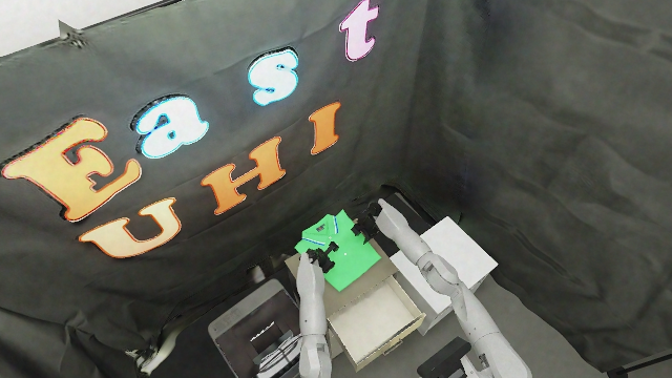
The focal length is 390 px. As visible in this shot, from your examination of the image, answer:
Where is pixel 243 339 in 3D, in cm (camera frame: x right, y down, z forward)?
(-46.7, 75.7, 197.0)

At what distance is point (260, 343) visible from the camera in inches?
77.84

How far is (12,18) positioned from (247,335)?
1686 mm

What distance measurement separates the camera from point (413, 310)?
1916mm

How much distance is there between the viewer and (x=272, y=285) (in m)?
2.131

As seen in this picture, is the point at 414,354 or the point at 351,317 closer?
the point at 351,317

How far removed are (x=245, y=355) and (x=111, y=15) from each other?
5.569 ft

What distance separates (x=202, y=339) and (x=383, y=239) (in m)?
1.476

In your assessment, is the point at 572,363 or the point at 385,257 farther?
the point at 572,363

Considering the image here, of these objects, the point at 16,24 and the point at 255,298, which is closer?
the point at 16,24

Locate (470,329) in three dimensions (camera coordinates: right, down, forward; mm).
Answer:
(490, 509, 1425)

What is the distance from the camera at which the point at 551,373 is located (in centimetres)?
249.1

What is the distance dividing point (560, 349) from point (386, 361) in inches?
44.98

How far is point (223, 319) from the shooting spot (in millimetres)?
2026

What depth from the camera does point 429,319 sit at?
2371 mm

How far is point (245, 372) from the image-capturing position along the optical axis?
74.83 inches

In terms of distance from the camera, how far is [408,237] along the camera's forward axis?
1.675 m
